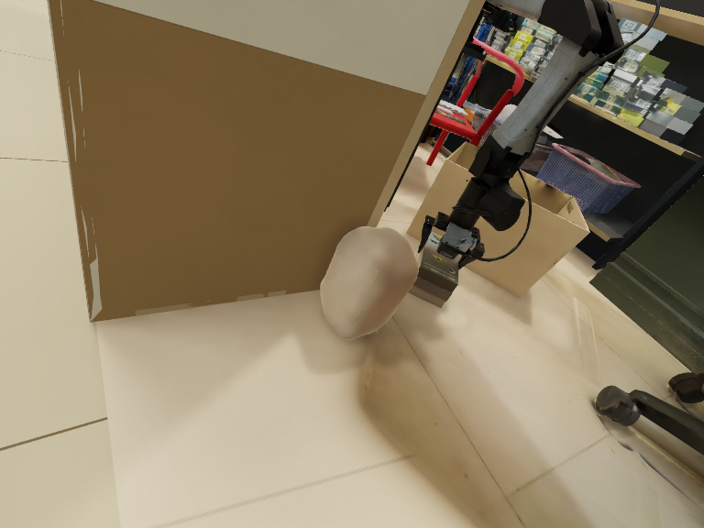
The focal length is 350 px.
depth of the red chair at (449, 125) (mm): 1129
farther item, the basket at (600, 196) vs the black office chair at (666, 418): basket
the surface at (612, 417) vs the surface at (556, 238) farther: surface at (556, 238)
